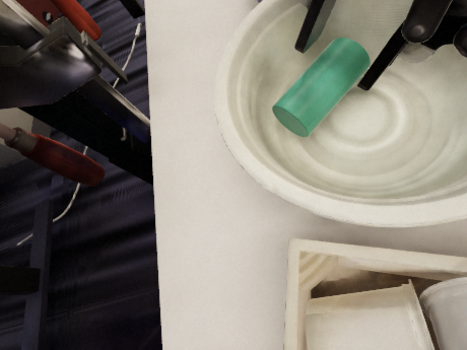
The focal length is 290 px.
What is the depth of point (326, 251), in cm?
10.7
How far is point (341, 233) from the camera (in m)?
0.163
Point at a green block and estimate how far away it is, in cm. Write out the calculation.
Position in the image: (318, 78)
Edge pixels: (285, 127), (359, 44)
Apparent size = sqrt((359 - 285)^2 + (127 - 44)^2) = 111 px
Actual size: about 6.5 cm
Depth = focal length * actual size / apparent size = 290 * 6.5 / 111 = 17.0 cm
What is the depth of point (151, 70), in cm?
28.2
